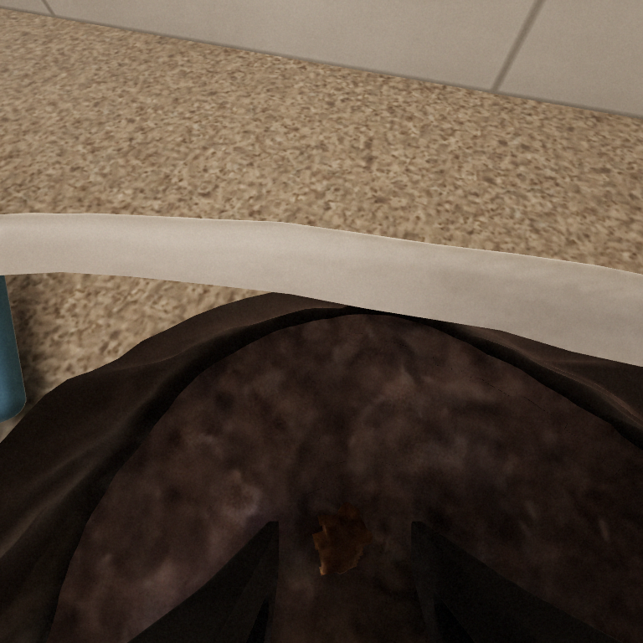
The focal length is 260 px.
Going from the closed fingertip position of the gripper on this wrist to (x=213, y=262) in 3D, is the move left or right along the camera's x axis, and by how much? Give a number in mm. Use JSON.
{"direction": "left", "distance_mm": 24}

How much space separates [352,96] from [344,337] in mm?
227

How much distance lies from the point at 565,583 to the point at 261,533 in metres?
0.088

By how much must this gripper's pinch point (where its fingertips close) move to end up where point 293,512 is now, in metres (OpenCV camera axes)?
(-0.016, -0.002, 0.009)

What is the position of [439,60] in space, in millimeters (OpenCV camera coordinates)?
(95, -210, 212)

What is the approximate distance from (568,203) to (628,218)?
3.7 centimetres

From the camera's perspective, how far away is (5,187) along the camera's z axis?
18.6 cm

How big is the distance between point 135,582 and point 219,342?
0.074 meters

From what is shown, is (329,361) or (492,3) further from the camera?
(492,3)

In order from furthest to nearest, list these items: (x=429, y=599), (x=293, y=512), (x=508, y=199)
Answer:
(x=508, y=199), (x=293, y=512), (x=429, y=599)

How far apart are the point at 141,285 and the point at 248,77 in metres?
0.211

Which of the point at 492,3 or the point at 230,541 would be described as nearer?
the point at 230,541

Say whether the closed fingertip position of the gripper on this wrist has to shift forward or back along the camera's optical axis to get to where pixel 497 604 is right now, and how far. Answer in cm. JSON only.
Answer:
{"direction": "back", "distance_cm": 3.5}

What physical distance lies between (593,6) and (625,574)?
0.301m

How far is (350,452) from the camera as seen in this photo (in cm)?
8.8

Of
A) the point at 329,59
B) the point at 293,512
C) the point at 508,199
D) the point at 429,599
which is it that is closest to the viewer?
the point at 429,599

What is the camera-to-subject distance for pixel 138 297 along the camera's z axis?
0.154 metres

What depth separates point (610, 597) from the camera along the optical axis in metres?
0.073

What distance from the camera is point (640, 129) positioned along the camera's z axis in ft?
0.666

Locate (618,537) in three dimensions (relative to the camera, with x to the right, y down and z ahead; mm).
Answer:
(89, 65, 79)

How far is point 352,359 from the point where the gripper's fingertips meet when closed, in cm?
5.5

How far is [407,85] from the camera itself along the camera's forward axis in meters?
0.225

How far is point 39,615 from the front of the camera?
0.247 feet

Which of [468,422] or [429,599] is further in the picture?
[468,422]

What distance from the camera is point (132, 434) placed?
0.096 m

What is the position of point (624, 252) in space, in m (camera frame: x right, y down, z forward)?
(0.187, -0.043, 0.163)

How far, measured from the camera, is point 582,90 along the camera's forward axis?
203mm
